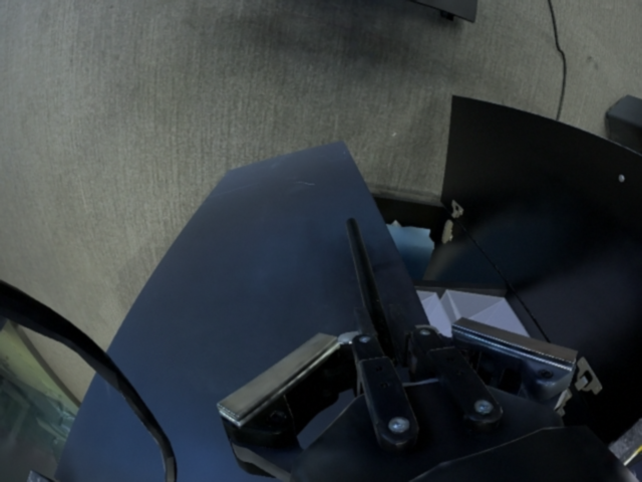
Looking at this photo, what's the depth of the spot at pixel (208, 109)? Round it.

It's roughly 28 inches from the lens.

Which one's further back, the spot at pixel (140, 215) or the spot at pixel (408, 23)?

The spot at pixel (140, 215) is further away.

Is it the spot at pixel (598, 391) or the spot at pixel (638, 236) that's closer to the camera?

The spot at pixel (638, 236) is closest.

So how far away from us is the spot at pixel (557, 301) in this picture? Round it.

Around 13 inches.

